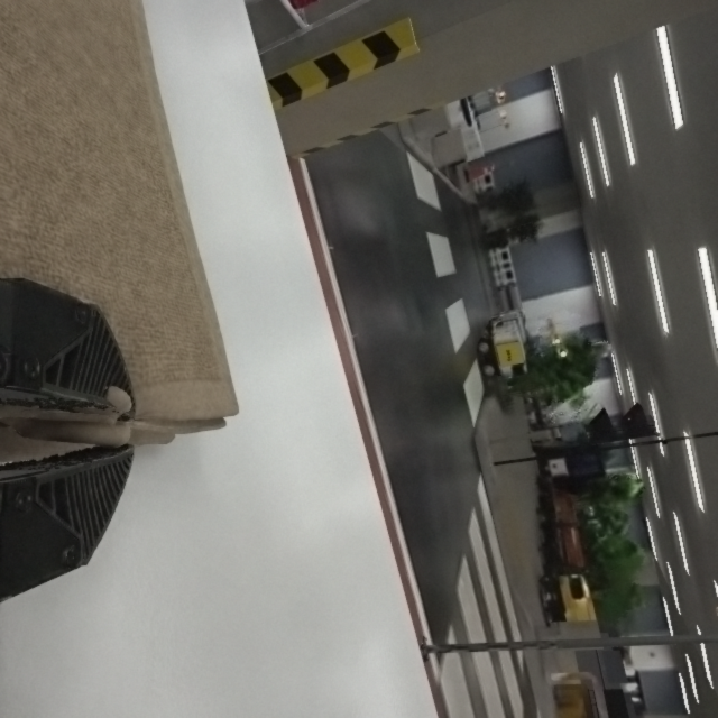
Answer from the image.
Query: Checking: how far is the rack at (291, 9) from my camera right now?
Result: 178.5 centimeters
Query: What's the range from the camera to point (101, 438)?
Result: 17.5 centimeters
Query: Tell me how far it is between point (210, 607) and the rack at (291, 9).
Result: 195.4 centimeters
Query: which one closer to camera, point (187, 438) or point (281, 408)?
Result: point (187, 438)
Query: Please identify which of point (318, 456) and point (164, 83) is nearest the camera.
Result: point (164, 83)
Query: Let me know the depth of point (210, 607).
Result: 29.4 centimeters
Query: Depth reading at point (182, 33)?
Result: 39.6 centimeters
